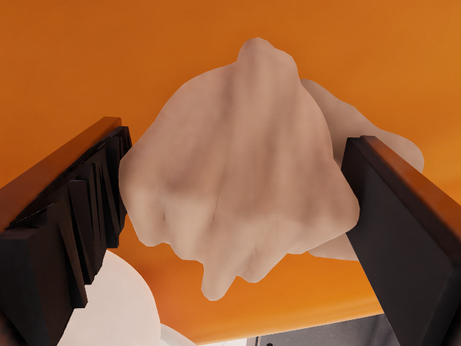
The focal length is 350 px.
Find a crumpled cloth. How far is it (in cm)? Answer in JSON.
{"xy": [276, 174], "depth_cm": 7.1}
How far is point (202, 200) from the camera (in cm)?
6.7
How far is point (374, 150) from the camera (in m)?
0.073
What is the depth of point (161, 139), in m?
0.068
